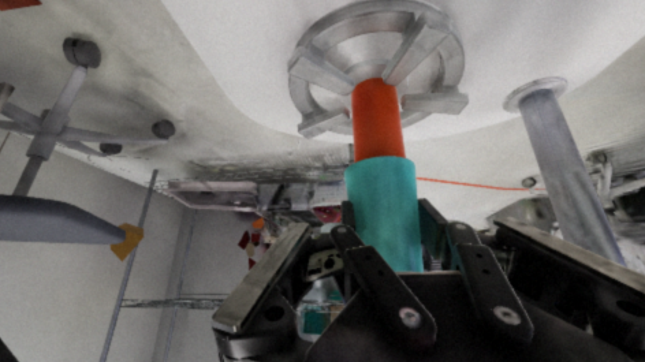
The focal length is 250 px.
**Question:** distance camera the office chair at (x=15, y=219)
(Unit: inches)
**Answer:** 22.1 in.

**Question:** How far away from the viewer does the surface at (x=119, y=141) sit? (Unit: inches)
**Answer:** 36.1 in.

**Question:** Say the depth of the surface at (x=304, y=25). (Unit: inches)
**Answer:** 6.1 in.

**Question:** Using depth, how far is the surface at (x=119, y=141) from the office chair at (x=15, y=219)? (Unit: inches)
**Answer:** 16.8 in.

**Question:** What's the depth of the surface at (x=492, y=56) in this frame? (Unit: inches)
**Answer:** 7.0 in.

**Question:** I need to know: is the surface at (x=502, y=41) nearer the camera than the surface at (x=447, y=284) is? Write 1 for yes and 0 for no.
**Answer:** 0

